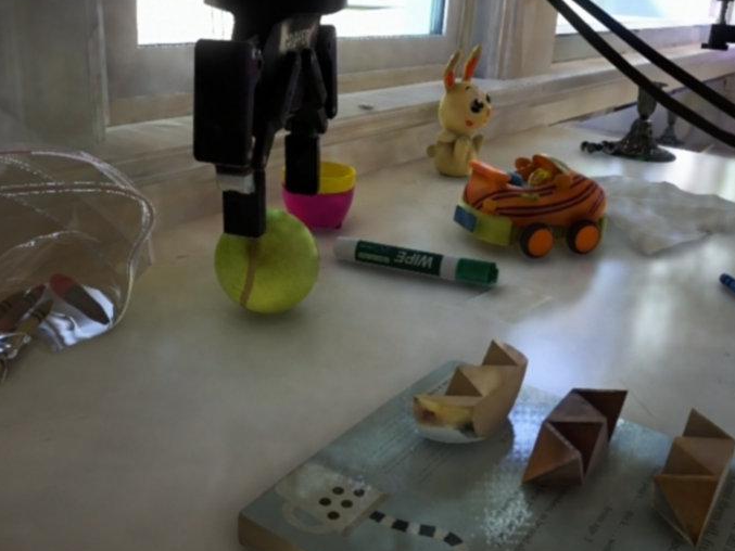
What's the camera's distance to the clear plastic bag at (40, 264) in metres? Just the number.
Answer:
0.39
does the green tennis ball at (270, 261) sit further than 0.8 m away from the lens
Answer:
No.
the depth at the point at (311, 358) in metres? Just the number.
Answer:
0.43
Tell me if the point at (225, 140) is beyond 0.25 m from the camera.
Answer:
Yes.
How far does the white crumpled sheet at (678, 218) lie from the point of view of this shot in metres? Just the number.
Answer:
0.69
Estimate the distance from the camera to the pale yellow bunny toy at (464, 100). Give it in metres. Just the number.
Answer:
0.77
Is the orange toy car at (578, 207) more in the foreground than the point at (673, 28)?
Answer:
Yes.
